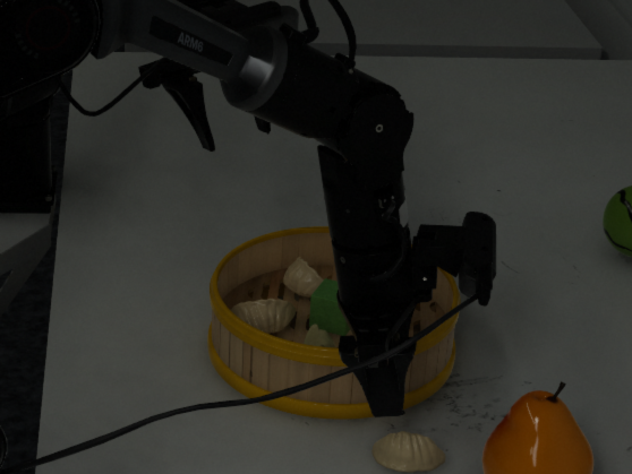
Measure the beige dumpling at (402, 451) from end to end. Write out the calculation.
Actual size ~ 5.9 cm
Opposite edges: (372, 448), (446, 456)
Size in pixels = sqrt((446 - 372)**2 + (456 - 448)**2) = 74 px
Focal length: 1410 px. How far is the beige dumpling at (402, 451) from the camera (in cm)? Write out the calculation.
Distance = focal length * actual size / size in pixels = 1410 * 5.9 / 74 = 112.4 cm
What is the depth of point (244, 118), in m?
1.687
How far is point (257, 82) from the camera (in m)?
0.890
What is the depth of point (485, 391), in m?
1.210
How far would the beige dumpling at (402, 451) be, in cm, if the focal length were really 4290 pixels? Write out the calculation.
Distance = focal length * actual size / size in pixels = 4290 * 5.9 / 74 = 342.0 cm
